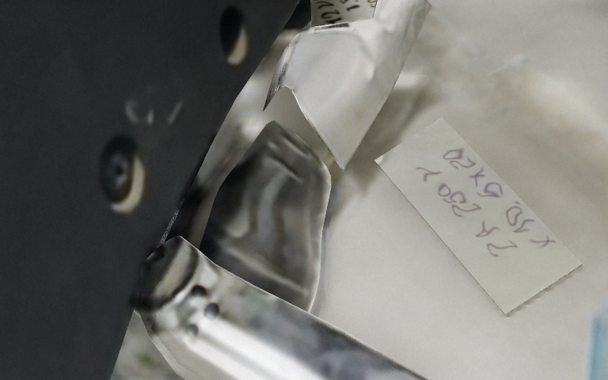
Prompt: What is the depth value of the white paper note at (x=494, y=252) (centimeters)?
Response: 20.8 cm

Prompt: Please tell me the depth of point (x=209, y=347) as seen from the camera. (in centimeters)
Response: 16.6 cm

Prompt: Need depth of point (x=347, y=354) from the camera. (in centimeters)
Response: 16.6 cm

Prompt: What is the true 3D distance from the white paper note at (x=494, y=252) to point (x=423, y=162) (centimeters)?
Response: 3.6 cm

